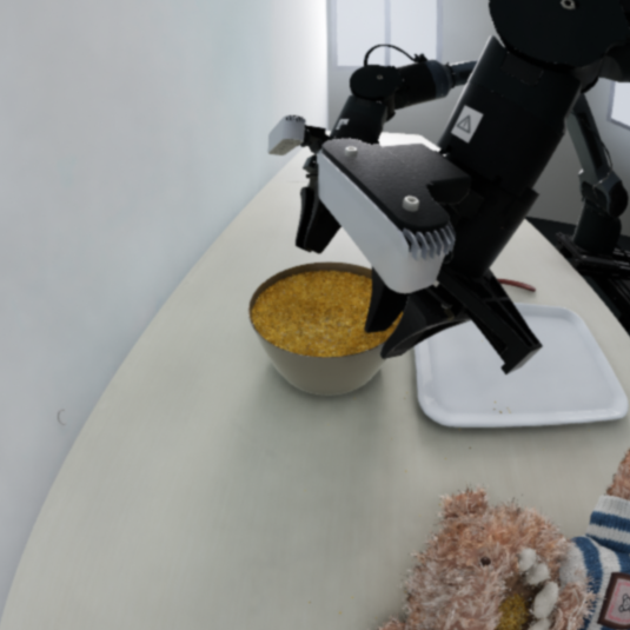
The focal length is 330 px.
Please give distance of the spot at [286, 224] from the brown teddy bear at pixel [471, 611]. Use centimeters. Just the number.
65.6

If you stretched a string from the spot at [400, 271] straight to the spot at [103, 524], how long would it be? Use centimeters. Just the number.
29.9

Based on this photo, what's the distance between the spot at [422, 393] and the spot at [140, 252]? Use centimeters. Just the number.
37.5

Is the spot at [422, 393] at a shallower depth than the spot at [400, 271]?
nope

what is distance of the spot at [140, 252] to the camera
Use centimeters. Just the number.
38.0

What's the distance between the spot at [131, 73] and the spot at [236, 399]? Use centimeters. Just the number.
40.9

